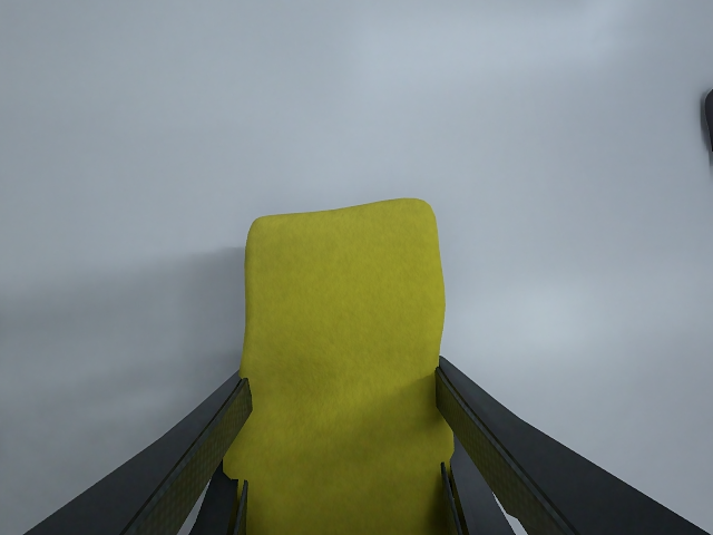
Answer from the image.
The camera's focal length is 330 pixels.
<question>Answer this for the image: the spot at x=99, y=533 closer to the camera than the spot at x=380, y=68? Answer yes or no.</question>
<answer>Yes.</answer>
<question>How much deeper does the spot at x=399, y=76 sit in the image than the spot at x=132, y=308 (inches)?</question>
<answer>1.1</answer>
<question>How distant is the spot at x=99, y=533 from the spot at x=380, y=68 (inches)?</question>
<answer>7.6</answer>
